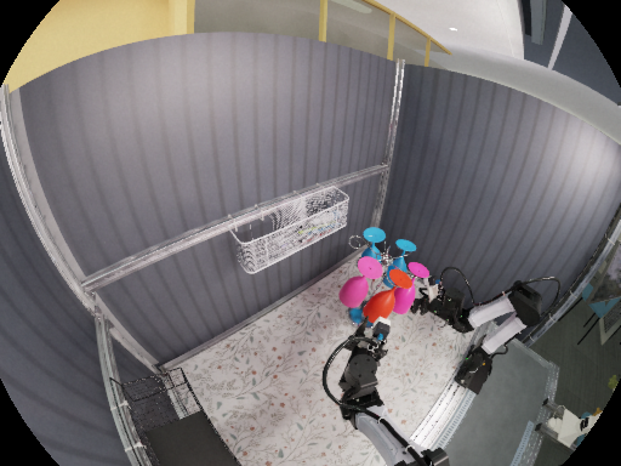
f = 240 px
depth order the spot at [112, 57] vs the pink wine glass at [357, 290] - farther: pink wine glass at [357, 290]
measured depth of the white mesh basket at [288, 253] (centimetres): 66.2
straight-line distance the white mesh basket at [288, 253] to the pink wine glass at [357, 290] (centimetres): 23.0
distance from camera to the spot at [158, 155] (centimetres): 41.2
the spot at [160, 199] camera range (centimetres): 46.3
